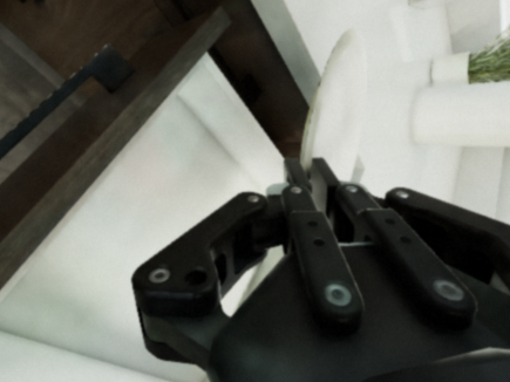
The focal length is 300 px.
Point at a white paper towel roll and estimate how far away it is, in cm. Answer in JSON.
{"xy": [504, 116], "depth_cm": 49.0}
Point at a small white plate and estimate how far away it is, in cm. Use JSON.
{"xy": [331, 121], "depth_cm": 22.9}
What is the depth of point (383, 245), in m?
0.085
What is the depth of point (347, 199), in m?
0.115
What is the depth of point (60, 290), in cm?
30.2
